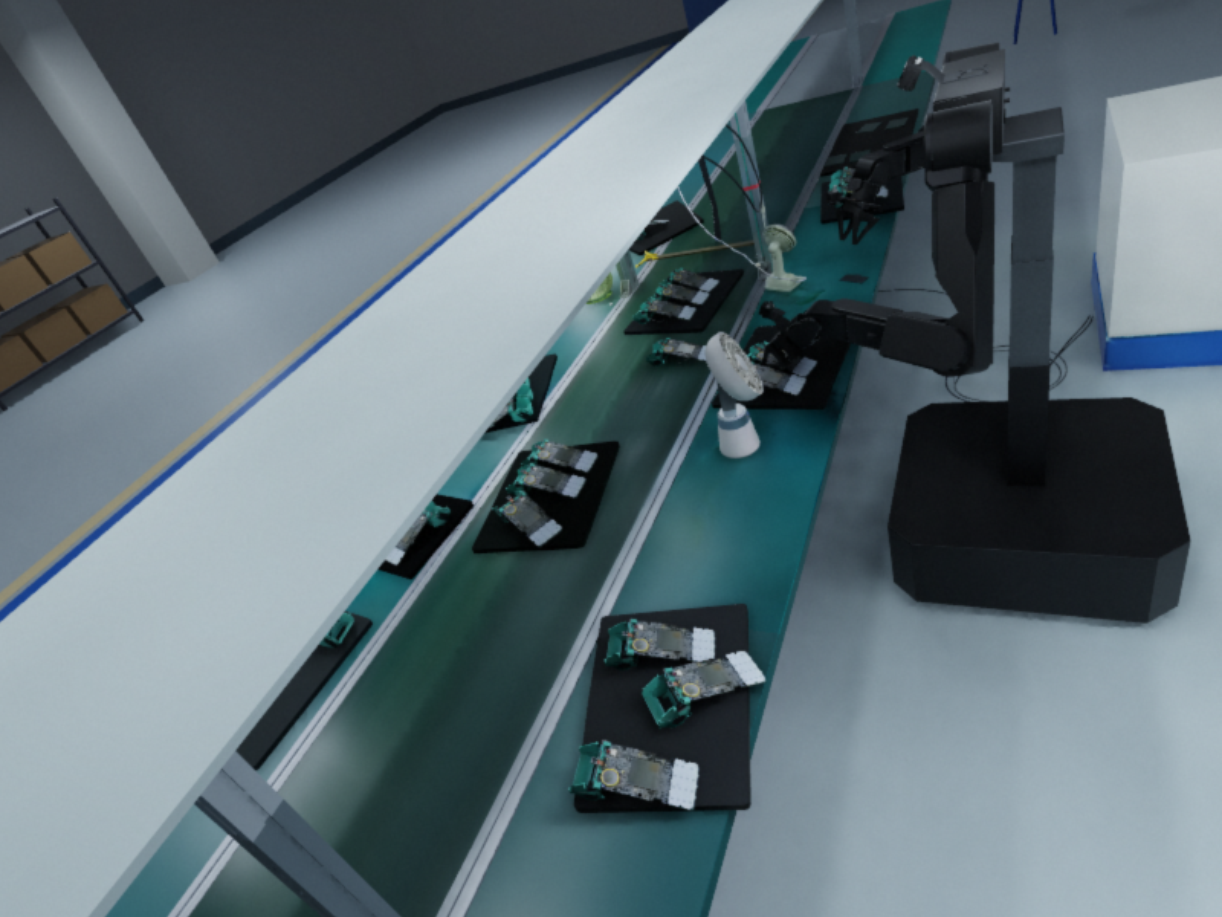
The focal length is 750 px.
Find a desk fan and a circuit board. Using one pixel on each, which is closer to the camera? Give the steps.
Desk fan: pixel (733, 373), depth ≈ 142.3 cm
Circuit board: pixel (697, 639), depth ≈ 119.6 cm
Compare the depths: 119.6 < 142.3
Closer to the camera: circuit board
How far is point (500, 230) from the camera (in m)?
1.586
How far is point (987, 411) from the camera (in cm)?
212.8
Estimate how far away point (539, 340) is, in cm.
107.3
